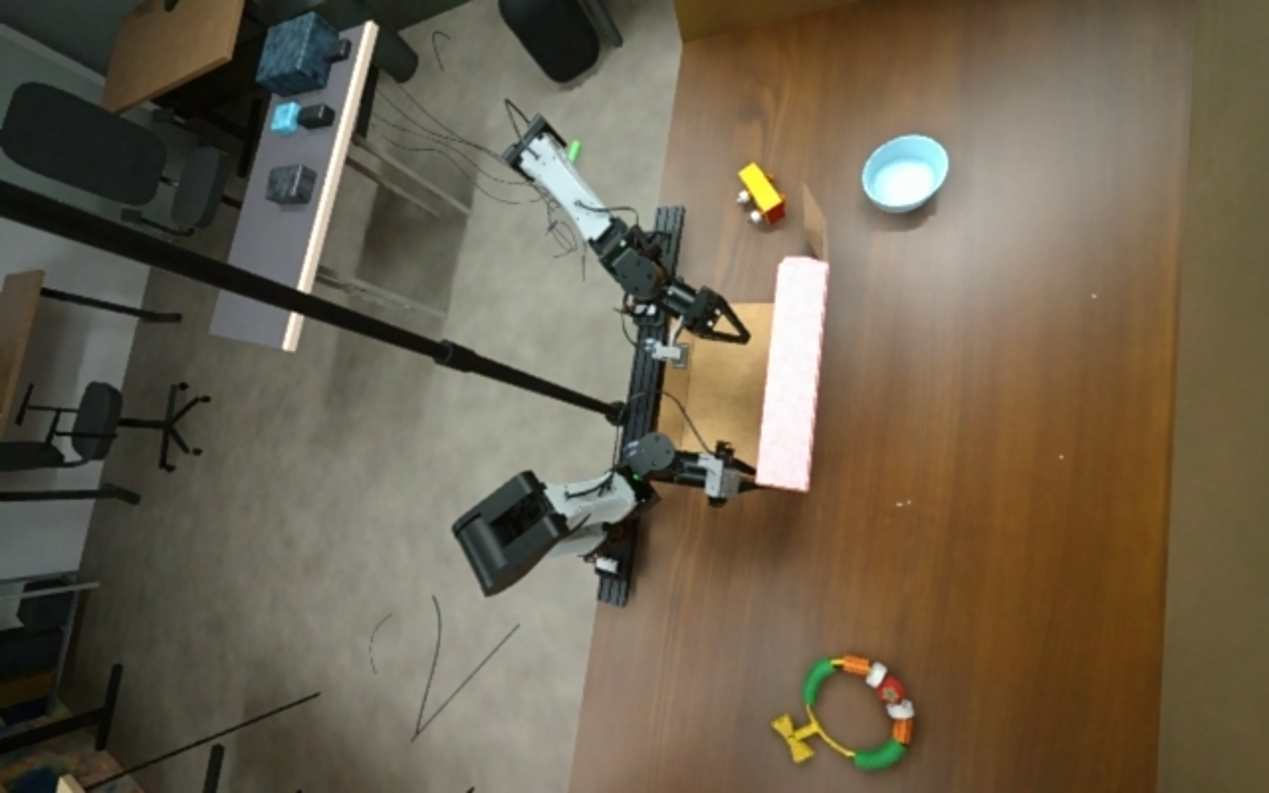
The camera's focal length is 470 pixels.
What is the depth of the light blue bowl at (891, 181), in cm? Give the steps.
Real span ≈ 11.7 cm
Opposite edges: (880, 147), (929, 197)
Span in pixels = √((929 − 880)² + (197 − 147)²) = 70 px
Distance from the camera = focal length × real span / span in pixels = 470 × 11.7 / 70 = 78.6 cm
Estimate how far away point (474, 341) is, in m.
2.24
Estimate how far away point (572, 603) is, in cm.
181.2
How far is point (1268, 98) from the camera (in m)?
0.52
